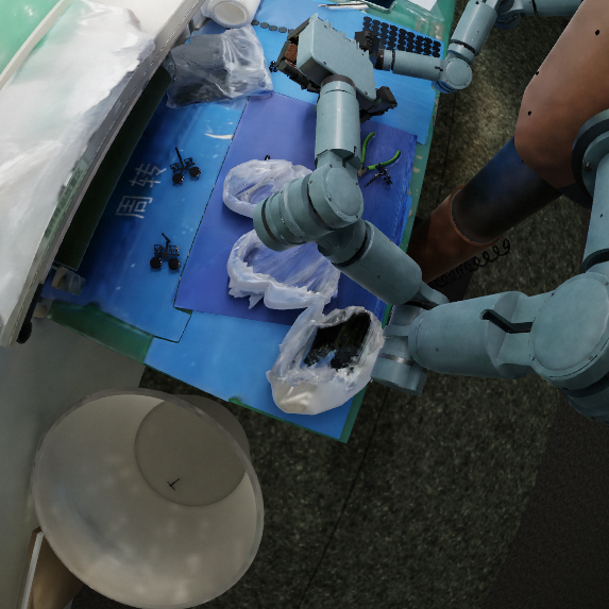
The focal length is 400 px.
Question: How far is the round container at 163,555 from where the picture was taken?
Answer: It's roughly 104.7 cm from the lens.

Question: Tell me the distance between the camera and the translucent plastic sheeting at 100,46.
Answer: I'd estimate 37.2 cm.

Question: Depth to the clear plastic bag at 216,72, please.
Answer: 72.9 cm from the camera.

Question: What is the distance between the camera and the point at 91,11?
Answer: Around 37.9 cm.

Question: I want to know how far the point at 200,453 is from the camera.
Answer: I'd say 150.8 cm.

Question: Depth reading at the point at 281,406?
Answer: 64.5 cm.

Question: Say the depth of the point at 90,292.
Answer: About 68.4 cm from the camera.

